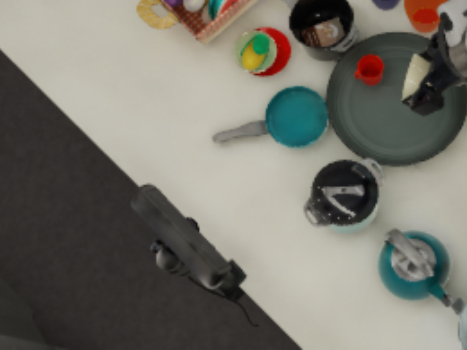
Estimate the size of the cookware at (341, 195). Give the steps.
Actual size ≈ 11.2 cm
Edges: (320, 217), (368, 169)
Size in pixels = √((368 - 320)² + (217 - 169)²) = 68 px
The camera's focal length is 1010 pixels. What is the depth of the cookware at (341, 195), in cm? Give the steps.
Depth = focal length × actual size / size in pixels = 1010 × 11.2 / 68 = 166.4 cm
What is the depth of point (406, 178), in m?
1.755
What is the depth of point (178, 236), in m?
1.350
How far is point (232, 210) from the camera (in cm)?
177.4
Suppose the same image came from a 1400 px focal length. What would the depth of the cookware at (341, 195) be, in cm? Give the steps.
Depth = focal length × actual size / size in pixels = 1400 × 11.2 / 68 = 230.6 cm
